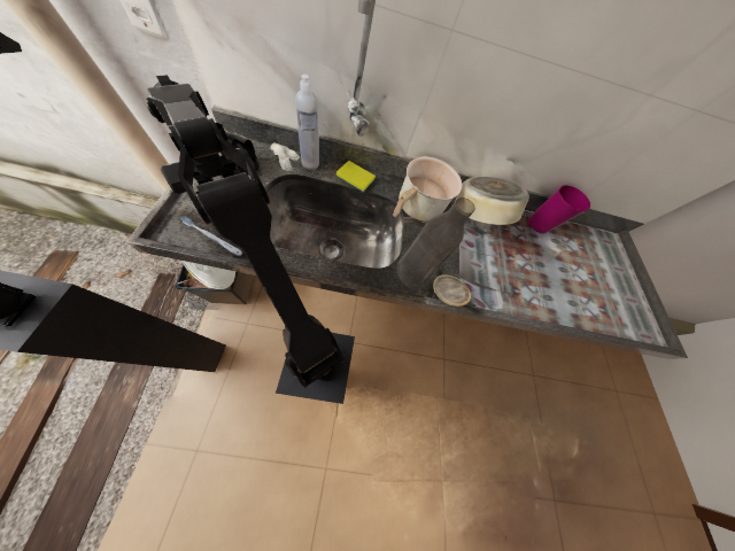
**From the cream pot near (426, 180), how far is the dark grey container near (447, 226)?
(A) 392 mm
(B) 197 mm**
(A) 392 mm

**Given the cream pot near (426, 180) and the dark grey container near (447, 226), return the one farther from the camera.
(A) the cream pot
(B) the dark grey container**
(A) the cream pot

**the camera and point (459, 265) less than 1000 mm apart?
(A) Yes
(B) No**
(A) Yes

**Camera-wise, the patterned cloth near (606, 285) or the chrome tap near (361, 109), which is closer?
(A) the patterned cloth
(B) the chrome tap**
(B) the chrome tap

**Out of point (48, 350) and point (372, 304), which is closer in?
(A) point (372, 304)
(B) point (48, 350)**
(B) point (48, 350)

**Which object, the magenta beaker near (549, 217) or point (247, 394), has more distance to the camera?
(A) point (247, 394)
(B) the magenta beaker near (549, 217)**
(A) point (247, 394)

